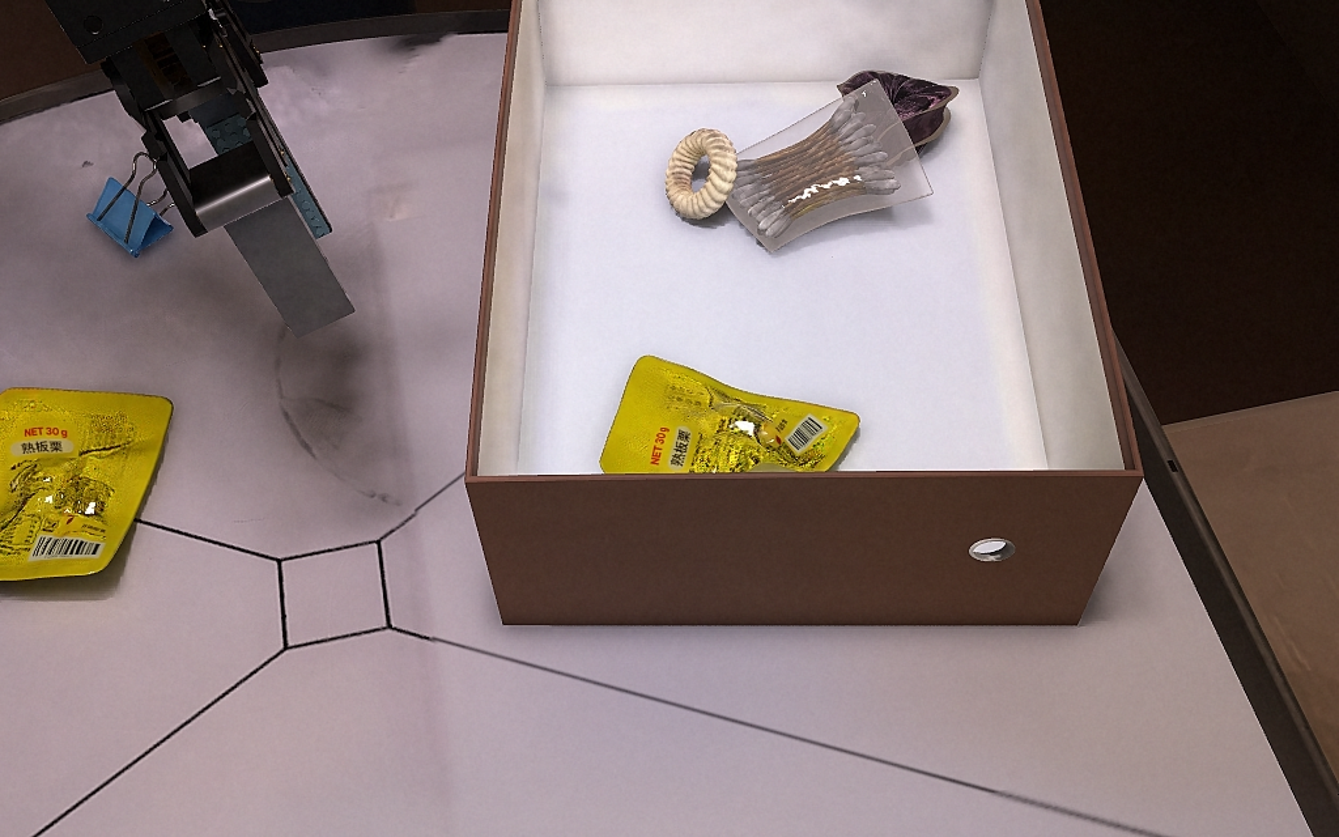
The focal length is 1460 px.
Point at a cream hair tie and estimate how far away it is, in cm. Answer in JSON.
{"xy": [726, 157], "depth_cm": 73.1}
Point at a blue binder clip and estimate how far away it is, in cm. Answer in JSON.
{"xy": [126, 230], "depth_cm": 75.9}
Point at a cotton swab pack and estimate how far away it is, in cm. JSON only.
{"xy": [781, 175], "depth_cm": 73.1}
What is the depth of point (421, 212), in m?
0.772
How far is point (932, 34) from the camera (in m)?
0.787
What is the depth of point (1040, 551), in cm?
56.9
